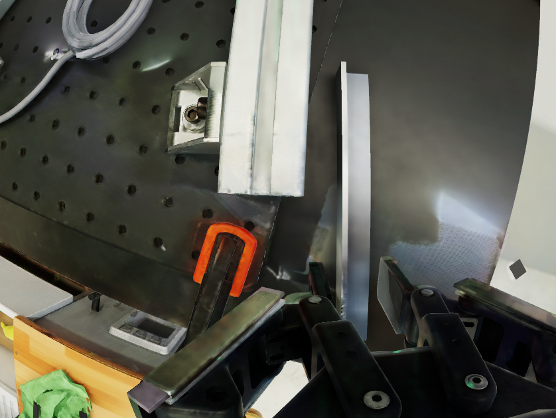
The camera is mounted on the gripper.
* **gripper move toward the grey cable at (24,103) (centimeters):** left 22.0, up 10.5, forward 4.3
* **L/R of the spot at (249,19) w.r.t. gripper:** left
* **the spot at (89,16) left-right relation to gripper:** left
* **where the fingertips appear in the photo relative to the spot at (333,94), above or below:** below
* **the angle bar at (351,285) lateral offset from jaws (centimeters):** right 0.6
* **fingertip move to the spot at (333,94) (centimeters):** left 0.3, up 9.5, forward 5.7
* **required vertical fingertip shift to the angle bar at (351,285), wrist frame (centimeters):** down 1.9
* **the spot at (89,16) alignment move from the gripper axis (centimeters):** left 17.5, up 16.4
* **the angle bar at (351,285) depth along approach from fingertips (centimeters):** 3.0
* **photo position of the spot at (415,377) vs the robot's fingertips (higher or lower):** lower
